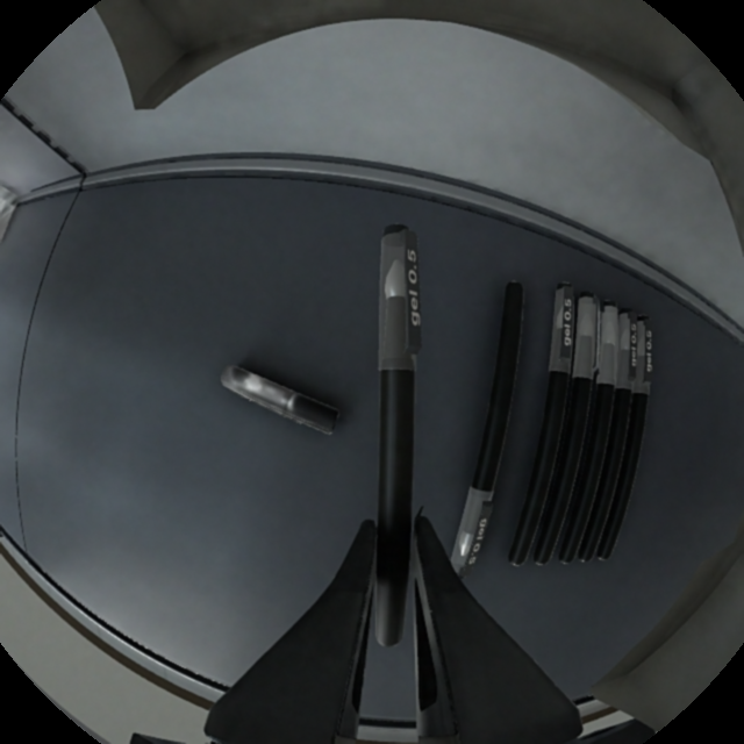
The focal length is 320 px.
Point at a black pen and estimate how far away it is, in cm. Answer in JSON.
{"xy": [390, 624], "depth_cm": 8.2}
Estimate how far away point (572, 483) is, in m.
0.128
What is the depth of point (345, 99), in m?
0.108
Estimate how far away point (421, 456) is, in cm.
14.1
